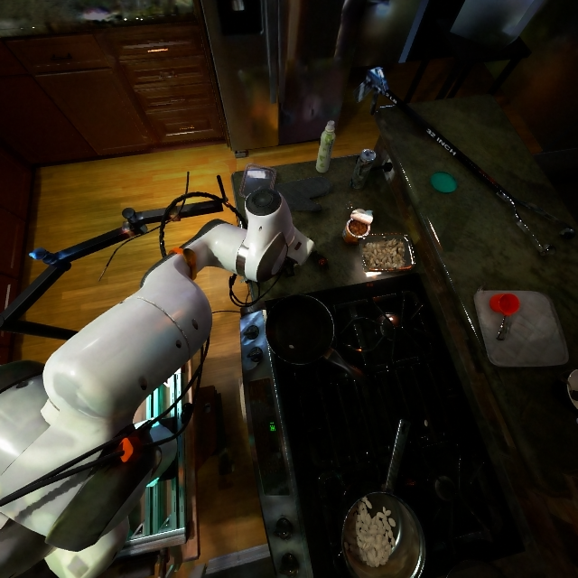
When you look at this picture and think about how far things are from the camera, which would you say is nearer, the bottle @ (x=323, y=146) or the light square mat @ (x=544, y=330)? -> light square mat
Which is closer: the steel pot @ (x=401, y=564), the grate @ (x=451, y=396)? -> steel pot
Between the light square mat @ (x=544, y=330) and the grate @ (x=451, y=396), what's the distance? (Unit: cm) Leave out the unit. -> 29.6
